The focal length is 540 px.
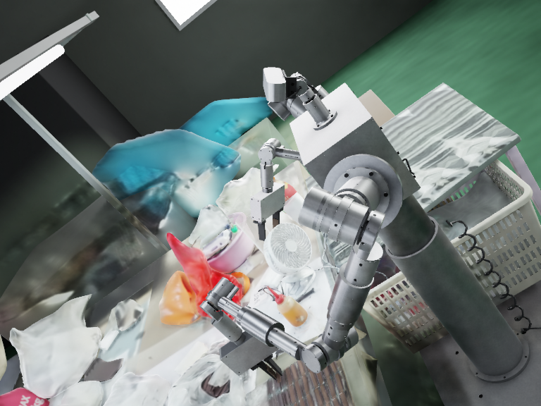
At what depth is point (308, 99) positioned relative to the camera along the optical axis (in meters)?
1.25

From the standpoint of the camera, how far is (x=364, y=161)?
1114mm

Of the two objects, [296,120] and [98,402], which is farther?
[98,402]

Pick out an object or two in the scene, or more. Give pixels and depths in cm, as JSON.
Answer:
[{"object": "white plastic basket", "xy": [521, 201], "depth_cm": 154.1}, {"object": "white electric fan", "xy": [284, 260], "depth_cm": 176.0}]

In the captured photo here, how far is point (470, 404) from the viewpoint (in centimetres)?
162.7

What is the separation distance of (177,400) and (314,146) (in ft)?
2.70

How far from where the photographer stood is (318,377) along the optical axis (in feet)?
4.79

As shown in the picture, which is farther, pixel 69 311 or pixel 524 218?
pixel 69 311

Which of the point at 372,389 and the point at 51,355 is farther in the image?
the point at 51,355

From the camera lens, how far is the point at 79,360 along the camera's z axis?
2.37 m

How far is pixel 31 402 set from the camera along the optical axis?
232.1 centimetres

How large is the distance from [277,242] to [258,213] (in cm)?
12.5

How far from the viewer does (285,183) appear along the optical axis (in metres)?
2.13

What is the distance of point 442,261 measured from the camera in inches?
55.84

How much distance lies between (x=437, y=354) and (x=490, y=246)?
0.42 metres

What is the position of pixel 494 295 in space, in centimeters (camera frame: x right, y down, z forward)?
(72.1, 29.8, 174.3)

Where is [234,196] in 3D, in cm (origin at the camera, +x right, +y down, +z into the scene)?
(-16.6, -3.1, 247.1)

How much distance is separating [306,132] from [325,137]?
0.11 metres
